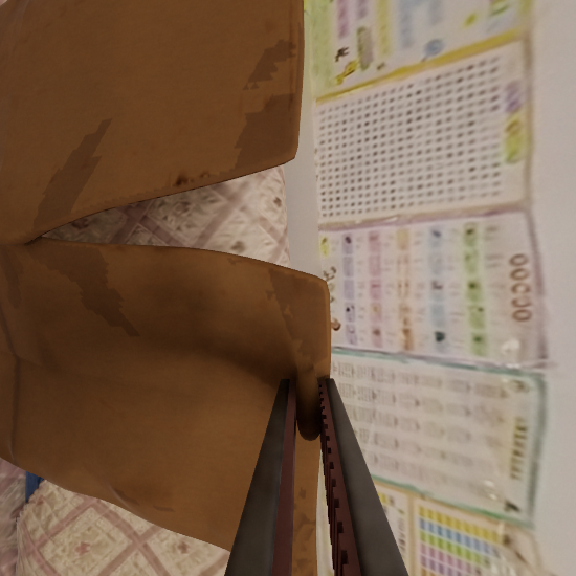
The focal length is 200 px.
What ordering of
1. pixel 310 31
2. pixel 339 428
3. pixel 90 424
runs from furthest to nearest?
pixel 310 31 → pixel 90 424 → pixel 339 428

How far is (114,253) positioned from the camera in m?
0.126

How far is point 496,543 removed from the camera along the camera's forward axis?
1.616ft

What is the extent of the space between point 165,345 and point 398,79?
2.419 feet

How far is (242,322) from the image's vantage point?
0.366ft

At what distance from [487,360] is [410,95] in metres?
0.673

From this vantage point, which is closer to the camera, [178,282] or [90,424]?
[178,282]

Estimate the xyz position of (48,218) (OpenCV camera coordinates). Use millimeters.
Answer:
(-149, -47, 133)

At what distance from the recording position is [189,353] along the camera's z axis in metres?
0.139

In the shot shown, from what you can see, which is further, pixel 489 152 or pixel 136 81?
pixel 489 152

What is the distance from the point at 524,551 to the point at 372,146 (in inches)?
40.84

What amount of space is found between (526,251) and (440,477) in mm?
593

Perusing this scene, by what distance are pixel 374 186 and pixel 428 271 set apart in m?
0.264

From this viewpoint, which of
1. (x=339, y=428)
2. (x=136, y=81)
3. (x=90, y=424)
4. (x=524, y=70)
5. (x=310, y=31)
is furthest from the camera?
(x=310, y=31)

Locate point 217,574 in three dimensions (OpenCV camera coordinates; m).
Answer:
(-0.122, 0.519, 0.432)

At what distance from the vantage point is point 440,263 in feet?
1.473

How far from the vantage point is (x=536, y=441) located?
1.398ft

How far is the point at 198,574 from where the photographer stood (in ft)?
1.424

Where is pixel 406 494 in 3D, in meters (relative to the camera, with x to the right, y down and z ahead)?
(0.335, 0.552, 0.569)

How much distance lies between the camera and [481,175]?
38.7 centimetres

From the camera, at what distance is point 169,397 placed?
0.156 metres

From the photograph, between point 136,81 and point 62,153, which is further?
point 62,153

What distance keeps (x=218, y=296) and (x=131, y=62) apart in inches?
6.14
